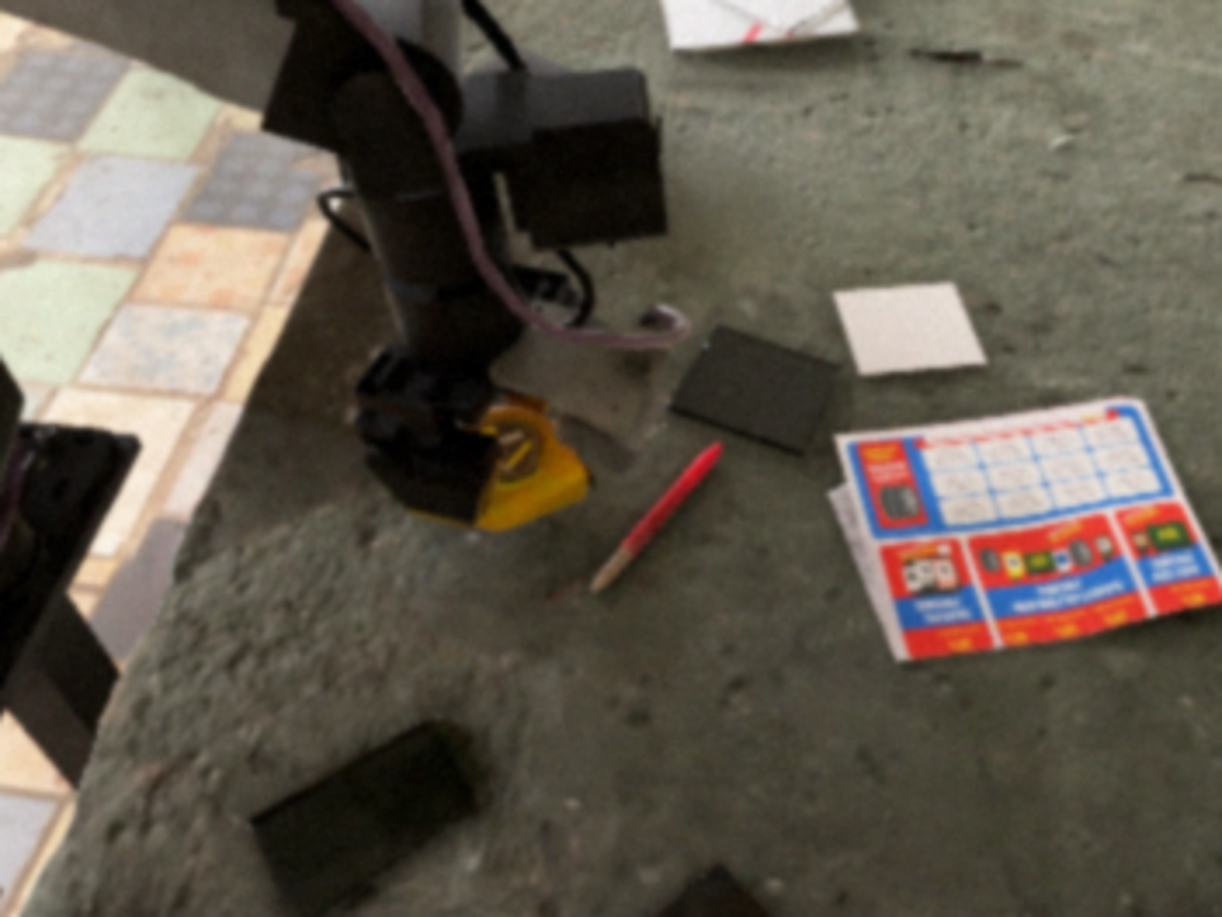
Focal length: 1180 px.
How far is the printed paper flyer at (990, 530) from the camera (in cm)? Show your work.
Physical size ≈ 21.7 cm
Edges: (850, 550), (1190, 504)
Size in pixels = √((1190 - 850)² + (550 - 504)²) = 343 px
Distance = focal length · physical size / size in pixels = 1180 · 21.7 / 343 = 74.7 cm
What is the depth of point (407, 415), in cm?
53.0
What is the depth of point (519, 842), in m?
0.571
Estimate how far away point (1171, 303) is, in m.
0.875
